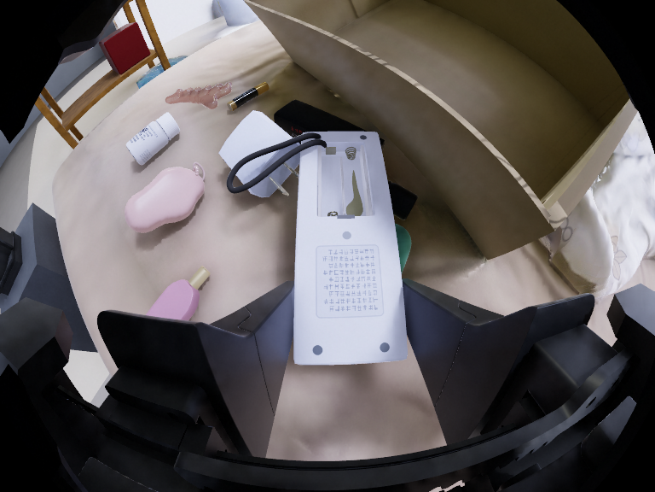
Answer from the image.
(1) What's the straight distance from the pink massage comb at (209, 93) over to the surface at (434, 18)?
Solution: That's roughly 25.4 cm.
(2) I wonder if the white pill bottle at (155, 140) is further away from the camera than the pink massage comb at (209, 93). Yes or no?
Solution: No
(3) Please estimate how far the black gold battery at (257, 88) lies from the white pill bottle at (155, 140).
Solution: Roughly 10.6 cm.
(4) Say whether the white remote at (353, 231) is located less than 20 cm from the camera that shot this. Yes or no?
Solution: Yes
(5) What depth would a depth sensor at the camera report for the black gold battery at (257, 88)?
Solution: 19.8 cm, roughly.
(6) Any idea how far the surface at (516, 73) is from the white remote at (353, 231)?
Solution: 21.6 cm or so.
